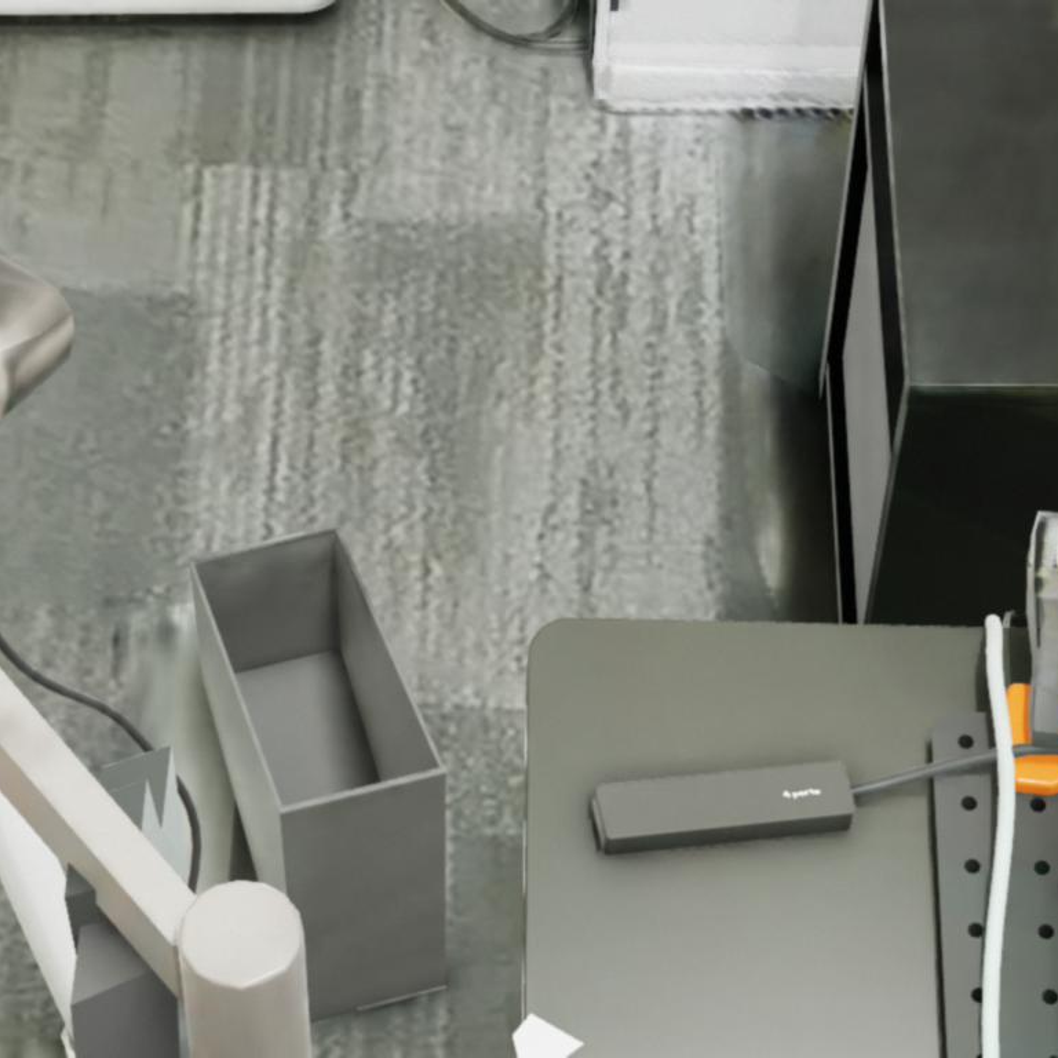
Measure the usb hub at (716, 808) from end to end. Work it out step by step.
Actual size ≈ 9.4 cm
Opposite edges: (596, 821), (851, 794)
Size in the image = √((851 - 596)² + (821 - 794)²) = 256 px
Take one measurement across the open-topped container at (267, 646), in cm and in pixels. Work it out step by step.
Actual size ≈ 29.3 cm
Opposite edges: (273, 538), (400, 1001)
Size in the image = √((400 - 273)² + (1001 - 538)²) = 480 px
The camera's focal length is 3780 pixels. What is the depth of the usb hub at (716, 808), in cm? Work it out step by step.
Distance = focal length · actual size / size in the image = 3780 · 9.4 / 256 = 138.8 cm
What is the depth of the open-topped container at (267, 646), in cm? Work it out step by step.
Distance = focal length · actual size / size in the image = 3780 · 29.3 / 480 = 230.7 cm
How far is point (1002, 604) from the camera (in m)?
2.183
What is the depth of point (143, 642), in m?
2.447
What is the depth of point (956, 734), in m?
1.405
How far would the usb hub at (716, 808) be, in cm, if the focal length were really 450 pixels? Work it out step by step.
Distance = focal length · actual size / size in the image = 450 · 9.4 / 256 = 16.5 cm
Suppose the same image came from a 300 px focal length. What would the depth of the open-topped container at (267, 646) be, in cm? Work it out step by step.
Distance = focal length · actual size / size in the image = 300 · 29.3 / 480 = 18.3 cm
